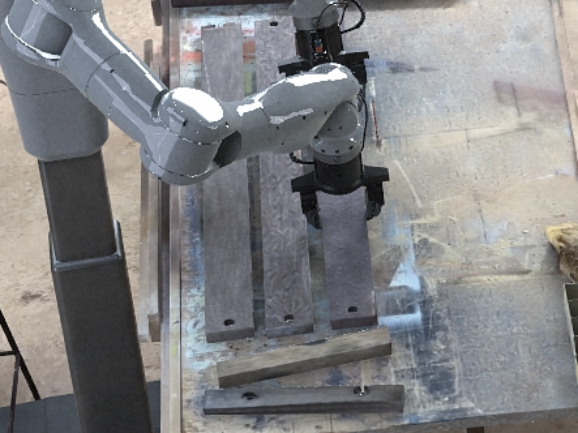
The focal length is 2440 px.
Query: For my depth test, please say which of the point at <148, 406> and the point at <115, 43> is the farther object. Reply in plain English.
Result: My answer is the point at <148, 406>.
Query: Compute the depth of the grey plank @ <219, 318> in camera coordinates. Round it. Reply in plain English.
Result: About 3.6 m from the camera.
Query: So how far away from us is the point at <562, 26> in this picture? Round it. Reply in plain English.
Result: Depth: 4.2 m.
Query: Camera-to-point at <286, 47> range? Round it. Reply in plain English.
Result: Looks like 4.2 m.
